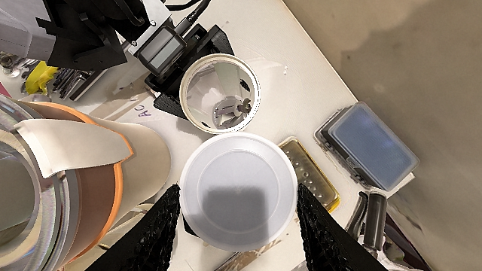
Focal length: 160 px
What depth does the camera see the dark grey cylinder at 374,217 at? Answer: approx. 30.7 cm
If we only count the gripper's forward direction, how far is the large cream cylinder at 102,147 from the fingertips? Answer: approx. 5.5 cm
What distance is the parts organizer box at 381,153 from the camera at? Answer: approx. 30.0 cm
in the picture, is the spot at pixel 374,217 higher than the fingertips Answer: no
